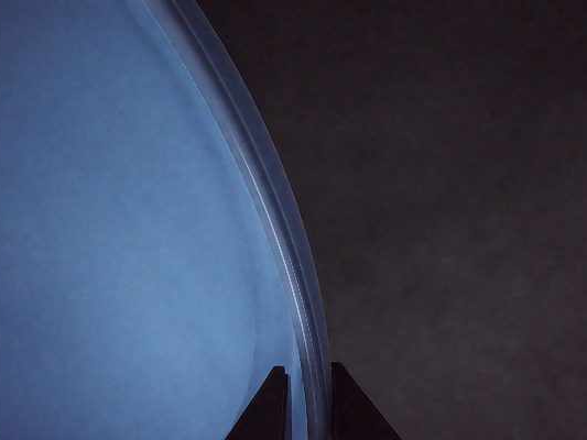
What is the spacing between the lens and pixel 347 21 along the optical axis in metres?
0.182

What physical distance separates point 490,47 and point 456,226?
0.045 meters

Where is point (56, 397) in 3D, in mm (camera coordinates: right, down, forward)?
(-57, 43, 187)

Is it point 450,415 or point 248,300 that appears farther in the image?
point 450,415

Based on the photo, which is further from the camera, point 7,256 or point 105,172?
point 7,256

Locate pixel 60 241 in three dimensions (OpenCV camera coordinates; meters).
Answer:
(-0.049, 0.004, 0.161)

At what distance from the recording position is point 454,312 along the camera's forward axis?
20.2 centimetres

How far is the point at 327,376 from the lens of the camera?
10.9 centimetres

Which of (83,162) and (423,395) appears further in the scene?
(423,395)

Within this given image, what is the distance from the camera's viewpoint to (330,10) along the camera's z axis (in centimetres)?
18.3

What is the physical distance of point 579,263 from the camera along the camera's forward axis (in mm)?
178

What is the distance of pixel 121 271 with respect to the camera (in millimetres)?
156

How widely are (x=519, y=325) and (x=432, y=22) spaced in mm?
77

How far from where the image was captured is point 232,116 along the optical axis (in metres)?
0.093

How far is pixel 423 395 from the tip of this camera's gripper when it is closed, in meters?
0.099

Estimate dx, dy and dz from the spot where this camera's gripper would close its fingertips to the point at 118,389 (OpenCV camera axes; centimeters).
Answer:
(-4.2, 0.8, 4.6)

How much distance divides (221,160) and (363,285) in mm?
93

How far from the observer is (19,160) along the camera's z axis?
0.157 meters

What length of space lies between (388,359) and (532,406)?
40 millimetres

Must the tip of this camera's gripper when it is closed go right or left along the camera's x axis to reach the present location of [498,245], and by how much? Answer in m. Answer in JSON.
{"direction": "right", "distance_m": 0.046}

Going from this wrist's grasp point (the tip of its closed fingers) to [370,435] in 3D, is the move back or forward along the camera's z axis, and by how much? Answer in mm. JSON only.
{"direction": "back", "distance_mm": 22}

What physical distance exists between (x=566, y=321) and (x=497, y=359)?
2.3 cm

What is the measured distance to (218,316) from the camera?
0.147 metres

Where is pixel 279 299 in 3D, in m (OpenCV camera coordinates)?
(-0.002, 0.014, 0.133)

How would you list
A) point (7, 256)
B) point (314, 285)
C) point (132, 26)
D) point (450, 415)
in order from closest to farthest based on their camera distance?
point (314, 285)
point (132, 26)
point (7, 256)
point (450, 415)

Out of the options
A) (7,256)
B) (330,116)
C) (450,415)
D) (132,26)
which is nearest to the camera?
(132,26)

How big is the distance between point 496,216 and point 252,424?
0.098 metres
